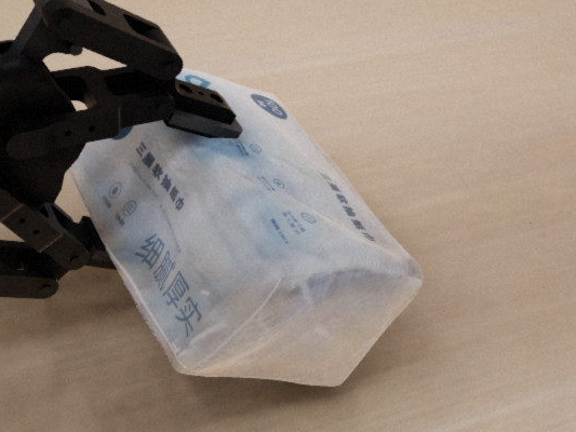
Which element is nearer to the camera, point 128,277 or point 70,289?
point 128,277

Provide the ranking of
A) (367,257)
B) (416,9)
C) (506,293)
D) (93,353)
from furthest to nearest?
(416,9) → (506,293) → (93,353) → (367,257)

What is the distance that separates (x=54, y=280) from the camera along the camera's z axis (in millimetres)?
448

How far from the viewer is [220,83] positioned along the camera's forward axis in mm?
481

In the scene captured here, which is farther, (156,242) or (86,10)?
(156,242)

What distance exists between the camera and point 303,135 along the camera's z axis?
495 mm

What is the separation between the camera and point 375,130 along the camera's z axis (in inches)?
24.30

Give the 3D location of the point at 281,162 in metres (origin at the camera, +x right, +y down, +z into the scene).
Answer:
(-0.003, -0.023, 0.443)

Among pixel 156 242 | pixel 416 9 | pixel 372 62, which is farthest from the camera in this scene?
pixel 416 9

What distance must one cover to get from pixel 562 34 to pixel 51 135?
17.48 inches

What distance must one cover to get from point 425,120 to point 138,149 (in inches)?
9.13

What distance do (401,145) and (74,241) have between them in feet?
0.779

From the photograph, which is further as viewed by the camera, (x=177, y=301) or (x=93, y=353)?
(x=93, y=353)

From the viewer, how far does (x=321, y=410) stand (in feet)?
1.499

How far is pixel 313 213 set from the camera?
0.418 m

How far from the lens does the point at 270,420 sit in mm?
451

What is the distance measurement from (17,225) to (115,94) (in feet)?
0.216

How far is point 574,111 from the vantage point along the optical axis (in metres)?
0.651

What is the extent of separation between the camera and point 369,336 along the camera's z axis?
0.437m

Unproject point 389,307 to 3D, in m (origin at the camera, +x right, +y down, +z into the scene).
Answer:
(0.042, 0.038, 0.429)

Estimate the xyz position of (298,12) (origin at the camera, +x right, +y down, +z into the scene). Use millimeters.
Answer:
(7, -140, 711)

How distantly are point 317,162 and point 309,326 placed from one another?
0.295 feet

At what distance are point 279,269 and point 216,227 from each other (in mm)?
35
